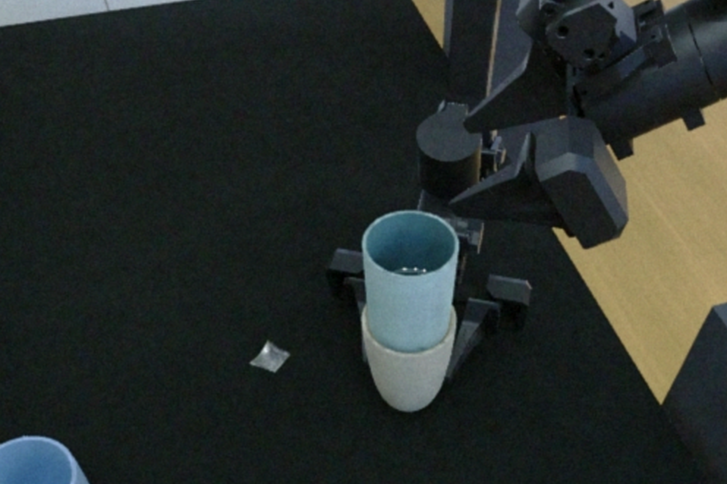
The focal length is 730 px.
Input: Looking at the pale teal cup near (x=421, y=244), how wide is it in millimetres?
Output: About 67 millimeters
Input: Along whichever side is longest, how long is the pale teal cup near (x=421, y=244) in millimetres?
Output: About 111 millimeters
